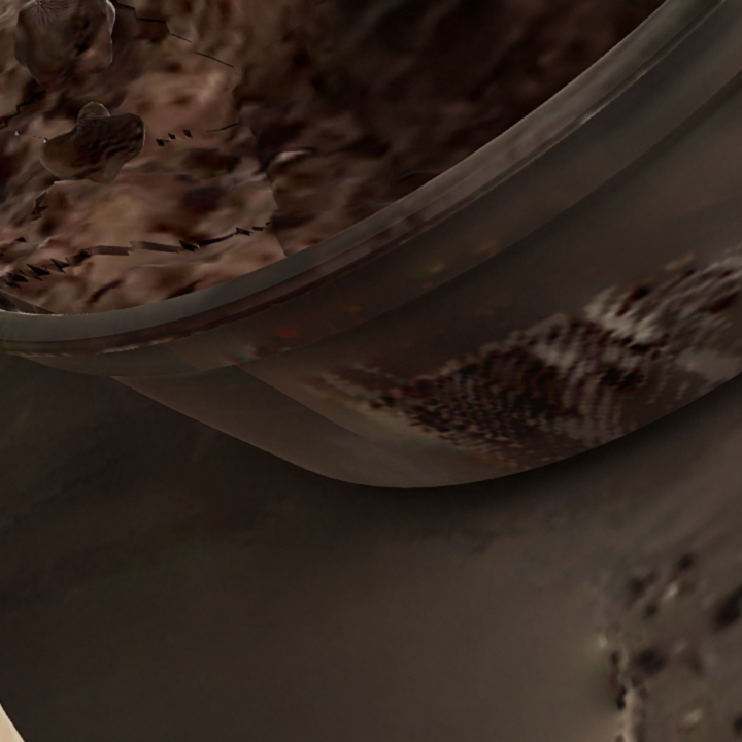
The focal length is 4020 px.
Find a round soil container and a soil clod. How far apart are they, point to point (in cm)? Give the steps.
Round soil container: pixel (448, 339), depth: about 42.7 cm
Soil clod: pixel (56, 33), depth: about 48.7 cm
Offset across the image: about 5.6 cm
Depth offset = 48.7 - 42.7 = 6.0 cm
Total distance = sqrt(offset across the image^2 + depth offset^2) = sqrt(5.6^2 + 6.0^2) = 8.2 cm
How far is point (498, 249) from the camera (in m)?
0.411
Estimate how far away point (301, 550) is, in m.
0.480
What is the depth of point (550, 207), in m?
0.408
